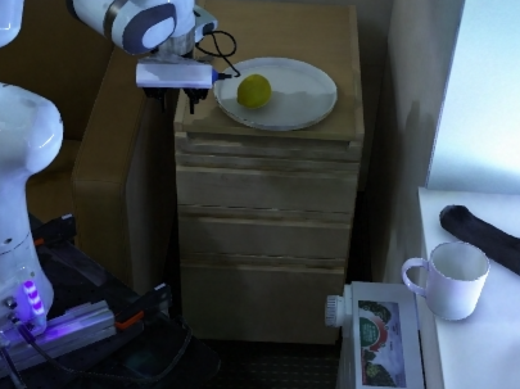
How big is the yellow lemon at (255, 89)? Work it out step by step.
Physical size ≈ 7.3 cm
Opposite edges: (246, 107), (262, 76)
Size in pixels = √((262 - 246)² + (107 - 76)²) = 35 px
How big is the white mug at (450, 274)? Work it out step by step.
Physical size ≈ 11.7 cm
Opposite edges: (425, 300), (477, 247)
Size in pixels = √((477 - 425)² + (300 - 247)²) = 74 px
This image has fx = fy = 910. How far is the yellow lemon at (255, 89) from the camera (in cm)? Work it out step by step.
Depth = focal length · physical size / size in pixels = 910 · 7.3 / 35 = 189.8 cm
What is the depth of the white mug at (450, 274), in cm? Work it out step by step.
Depth = focal length · physical size / size in pixels = 910 · 11.7 / 74 = 143.9 cm
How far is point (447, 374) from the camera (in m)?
1.358
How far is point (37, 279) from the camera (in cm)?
132.1
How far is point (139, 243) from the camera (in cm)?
198.8
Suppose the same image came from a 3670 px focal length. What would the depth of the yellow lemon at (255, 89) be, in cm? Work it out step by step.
Depth = focal length · physical size / size in pixels = 3670 · 7.3 / 35 = 765.5 cm
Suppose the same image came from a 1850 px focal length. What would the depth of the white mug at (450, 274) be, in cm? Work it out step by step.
Depth = focal length · physical size / size in pixels = 1850 · 11.7 / 74 = 292.5 cm
